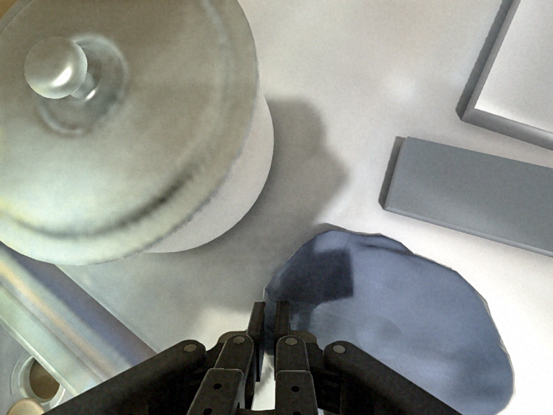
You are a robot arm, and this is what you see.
I want to know how far the blue-grey whetstone at pixel (505, 212) is from the metal pot at pixel (191, 235).
Answer: 7.5 inches or so.
How long would a straight line from the spot at (68, 330) to the spot at (192, 385) be?
Answer: Just about 7.6 inches.
Is distance camera to the blue-grey whetstone at pixel (505, 212) smaller than 3.6 inches? Yes or no?
Answer: No.
What is the Euclidean distance between the spot at (446, 176) and the spot at (203, 117)?
Answer: approx 6.0 inches
camera to the metal pot at pixel (191, 235) distance pls
Answer: Somewhere near 6.5 inches.
Which object lies further away from the lens, the spot at (203, 117) or the spot at (408, 349)?
Answer: The spot at (408, 349) sits farther back.
